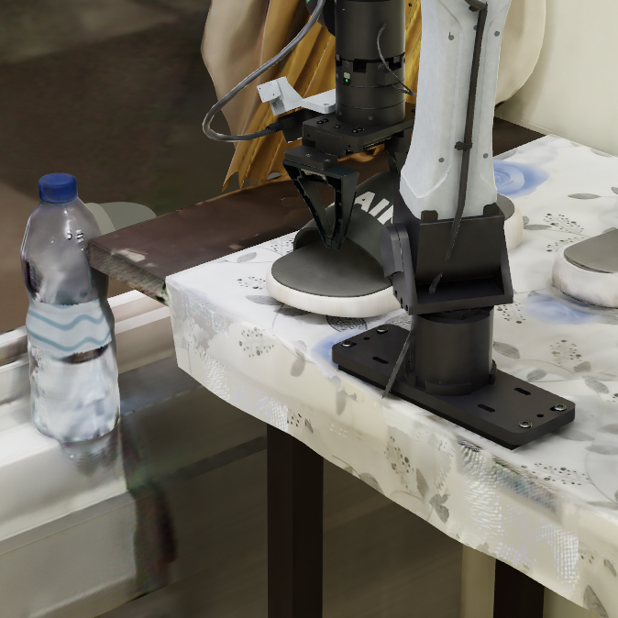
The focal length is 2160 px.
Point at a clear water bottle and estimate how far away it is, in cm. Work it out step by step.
Location: (82, 334)
Edges: (61, 203), (78, 440)
Apparent span = √((78 − 61)² + (440 − 203)²) = 238 px
Physical span ≈ 22.9 cm
Depth = focal length × physical span ÷ apparent span = 2160 × 22.9 ÷ 238 = 207.8 cm
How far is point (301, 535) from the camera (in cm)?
207.3
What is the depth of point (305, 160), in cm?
175.3
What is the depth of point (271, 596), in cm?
212.1
